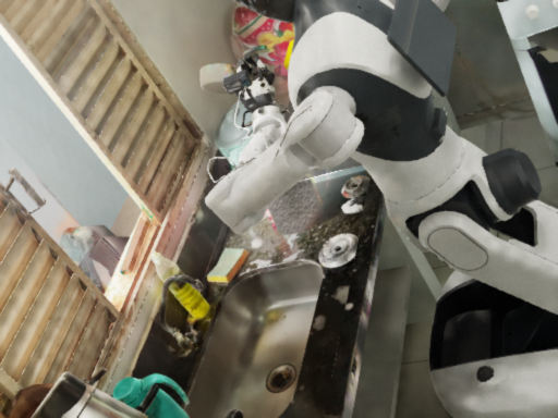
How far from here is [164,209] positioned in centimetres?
222.4

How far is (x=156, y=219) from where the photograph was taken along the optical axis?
2.188 m

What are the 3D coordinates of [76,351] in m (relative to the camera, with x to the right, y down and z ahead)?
(-0.452, 0.318, 1.825)

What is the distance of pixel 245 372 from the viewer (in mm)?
2103

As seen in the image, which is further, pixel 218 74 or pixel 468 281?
pixel 468 281

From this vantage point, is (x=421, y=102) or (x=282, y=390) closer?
(x=421, y=102)

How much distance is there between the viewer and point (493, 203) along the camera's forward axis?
1.844m

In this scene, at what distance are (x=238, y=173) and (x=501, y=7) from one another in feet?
3.754

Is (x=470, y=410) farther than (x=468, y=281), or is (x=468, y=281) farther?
(x=468, y=281)

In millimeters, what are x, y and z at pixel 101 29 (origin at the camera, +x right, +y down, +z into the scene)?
(-469, -475, 2162)

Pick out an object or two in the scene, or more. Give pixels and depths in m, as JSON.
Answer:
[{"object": "window shutter", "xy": [62, 61], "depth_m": 2.020}]

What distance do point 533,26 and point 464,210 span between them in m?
0.860

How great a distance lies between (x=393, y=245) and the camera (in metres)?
2.608

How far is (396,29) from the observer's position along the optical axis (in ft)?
5.193

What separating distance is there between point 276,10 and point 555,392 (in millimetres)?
1140

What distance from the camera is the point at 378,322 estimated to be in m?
2.536

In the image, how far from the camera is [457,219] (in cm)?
185.3

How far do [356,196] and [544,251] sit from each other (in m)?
0.504
